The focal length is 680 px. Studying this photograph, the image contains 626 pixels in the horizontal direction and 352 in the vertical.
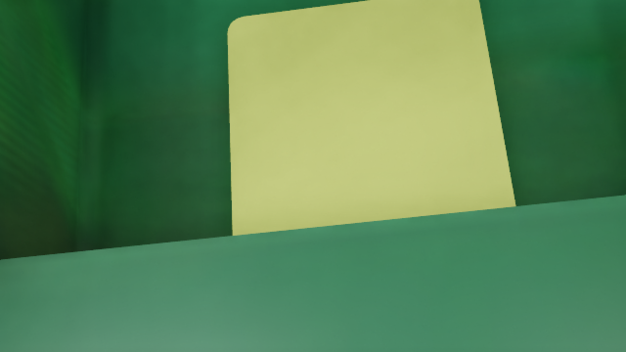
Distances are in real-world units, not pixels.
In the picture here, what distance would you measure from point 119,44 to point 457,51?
0.10 meters

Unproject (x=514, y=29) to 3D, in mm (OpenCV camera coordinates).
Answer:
(59, -43, 200)

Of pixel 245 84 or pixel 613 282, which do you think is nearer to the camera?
pixel 613 282

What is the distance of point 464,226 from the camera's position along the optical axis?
11.7 centimetres

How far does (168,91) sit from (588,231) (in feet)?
0.44

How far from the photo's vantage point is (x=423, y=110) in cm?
19.1

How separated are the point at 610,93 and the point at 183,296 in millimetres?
135

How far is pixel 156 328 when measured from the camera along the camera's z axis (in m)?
0.12

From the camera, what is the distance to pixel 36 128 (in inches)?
7.04

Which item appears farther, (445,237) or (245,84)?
(245,84)

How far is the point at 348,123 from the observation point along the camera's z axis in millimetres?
193

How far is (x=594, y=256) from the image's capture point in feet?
0.37

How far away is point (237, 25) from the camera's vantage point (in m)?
0.21

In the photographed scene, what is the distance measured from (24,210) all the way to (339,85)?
0.299ft

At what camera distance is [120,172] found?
0.20 metres

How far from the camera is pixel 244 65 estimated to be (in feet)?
0.67

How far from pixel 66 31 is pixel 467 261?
14.5 centimetres

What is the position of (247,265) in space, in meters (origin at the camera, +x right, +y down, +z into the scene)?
(-0.011, 0.016, 0.119)

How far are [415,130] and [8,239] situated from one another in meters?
0.11

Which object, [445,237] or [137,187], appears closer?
[445,237]

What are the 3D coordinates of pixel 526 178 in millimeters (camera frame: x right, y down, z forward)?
(58, 1, 184)
